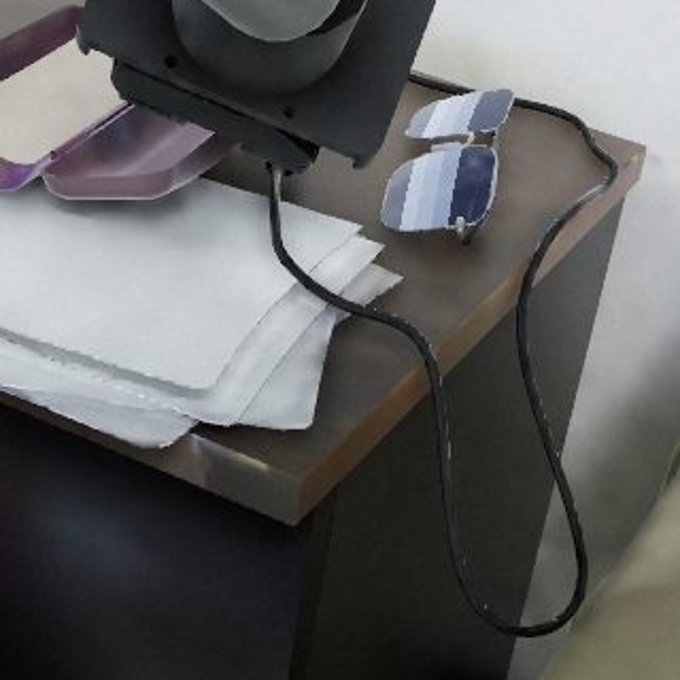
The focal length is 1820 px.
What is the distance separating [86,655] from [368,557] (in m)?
0.108

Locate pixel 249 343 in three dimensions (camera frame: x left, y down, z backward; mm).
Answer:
(29, 1, -592)

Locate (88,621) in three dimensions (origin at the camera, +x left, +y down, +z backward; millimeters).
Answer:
(89, 100, -643)

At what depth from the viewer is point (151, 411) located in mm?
558

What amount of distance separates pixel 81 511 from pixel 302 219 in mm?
134

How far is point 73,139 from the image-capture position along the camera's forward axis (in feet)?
2.177

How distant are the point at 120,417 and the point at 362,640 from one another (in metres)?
0.168

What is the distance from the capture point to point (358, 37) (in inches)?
23.15

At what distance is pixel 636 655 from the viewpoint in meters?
0.363

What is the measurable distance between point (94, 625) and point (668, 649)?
0.319 meters

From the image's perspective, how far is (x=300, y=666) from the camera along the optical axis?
617 mm

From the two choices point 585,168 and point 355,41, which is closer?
point 355,41

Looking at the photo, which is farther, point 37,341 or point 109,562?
point 109,562

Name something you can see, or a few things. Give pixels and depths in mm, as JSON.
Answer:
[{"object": "blue tinted glasses", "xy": [449, 173], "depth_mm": 705}, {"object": "black charging cable", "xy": [275, 202], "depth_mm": 660}]

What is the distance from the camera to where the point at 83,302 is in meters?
0.585

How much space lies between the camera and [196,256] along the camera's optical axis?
2.059ft

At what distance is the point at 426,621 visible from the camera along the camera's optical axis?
29.59 inches

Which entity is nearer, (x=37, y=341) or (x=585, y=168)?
(x=37, y=341)
